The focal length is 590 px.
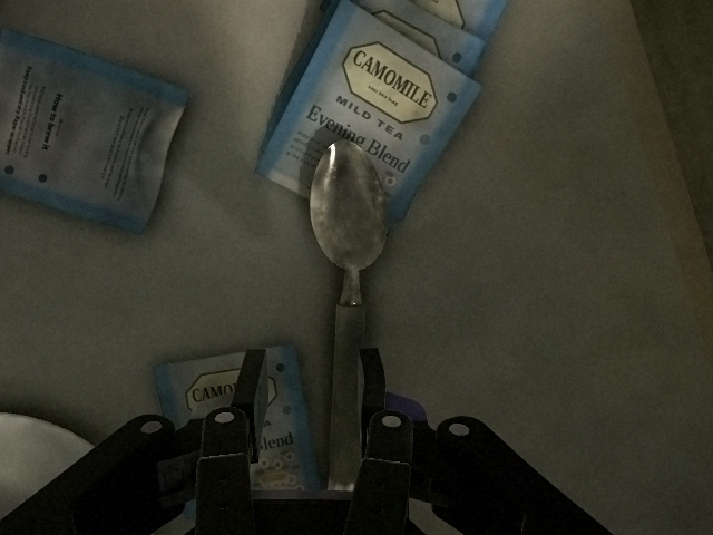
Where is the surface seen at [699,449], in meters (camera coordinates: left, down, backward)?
(-0.159, 0.085, -0.280)

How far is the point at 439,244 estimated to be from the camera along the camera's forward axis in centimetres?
26.0

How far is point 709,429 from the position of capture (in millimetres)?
279

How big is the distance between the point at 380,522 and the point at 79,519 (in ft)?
0.221

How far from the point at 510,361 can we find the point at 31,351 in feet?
0.711

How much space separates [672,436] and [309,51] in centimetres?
23.8

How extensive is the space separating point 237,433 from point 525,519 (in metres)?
0.074

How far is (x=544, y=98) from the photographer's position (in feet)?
0.829

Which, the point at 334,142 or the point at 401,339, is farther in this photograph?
the point at 401,339

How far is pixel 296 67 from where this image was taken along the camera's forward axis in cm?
24.4

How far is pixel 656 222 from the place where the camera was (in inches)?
10.34

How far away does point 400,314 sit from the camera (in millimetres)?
265

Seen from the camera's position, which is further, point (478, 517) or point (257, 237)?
point (257, 237)

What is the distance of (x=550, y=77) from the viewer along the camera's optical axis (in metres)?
0.251

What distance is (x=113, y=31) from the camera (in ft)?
0.792

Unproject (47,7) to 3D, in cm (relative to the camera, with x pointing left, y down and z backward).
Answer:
(12.8, -10.7, -23.9)

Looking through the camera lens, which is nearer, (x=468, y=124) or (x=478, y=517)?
(x=478, y=517)
